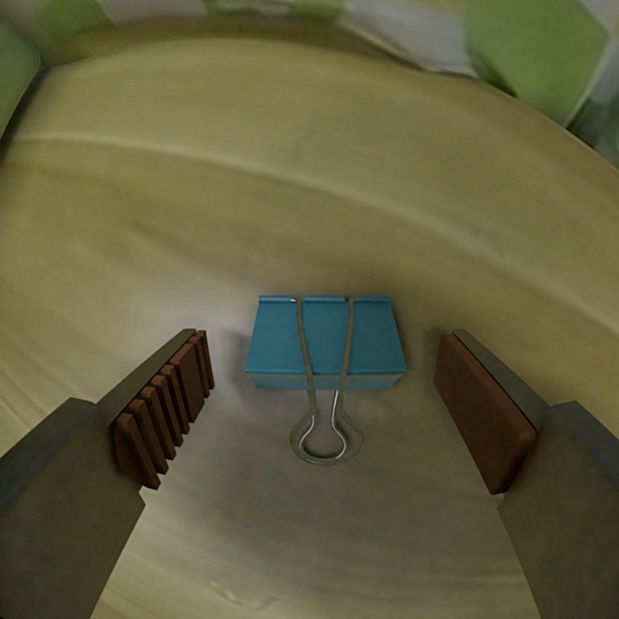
range to the spot at pixel 500,540: 8 centimetres
the spot at pixel 194,134 camera distance: 11 centimetres
the spot at pixel 404,111 distance to camera: 10 centimetres
measured depth of the spot at pixel 354,274: 10 centimetres
